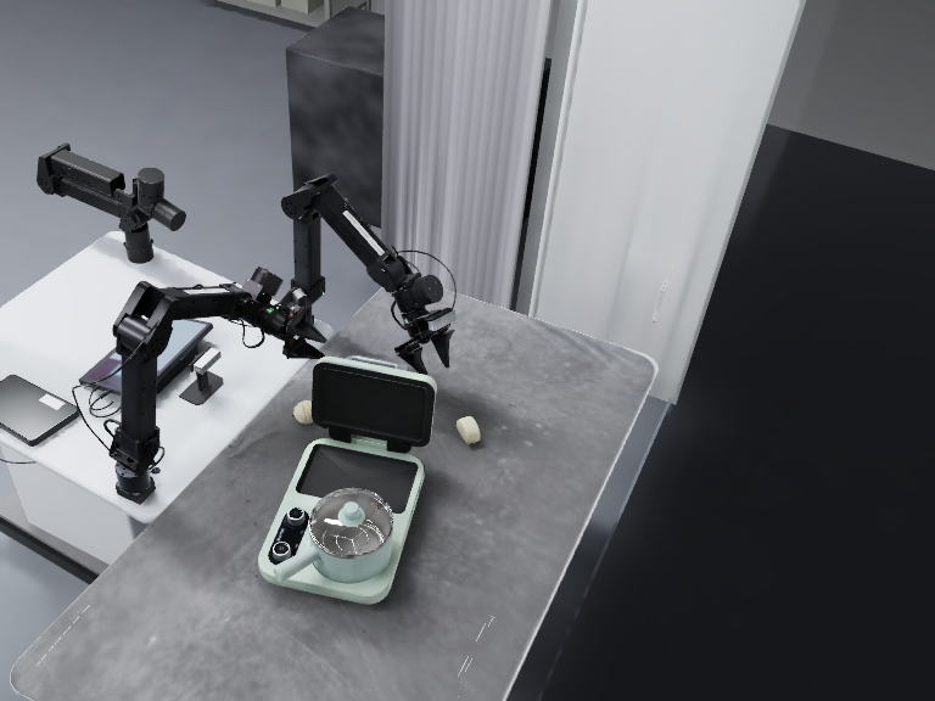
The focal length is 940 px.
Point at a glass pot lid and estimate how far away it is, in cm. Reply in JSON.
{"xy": [348, 530], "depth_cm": 171.5}
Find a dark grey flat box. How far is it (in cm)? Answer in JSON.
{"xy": [32, 424], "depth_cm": 200.5}
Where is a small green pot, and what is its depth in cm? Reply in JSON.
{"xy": [347, 573], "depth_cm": 172.9}
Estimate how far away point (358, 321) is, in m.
2.388
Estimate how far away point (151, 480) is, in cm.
191.9
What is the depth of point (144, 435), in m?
1.825
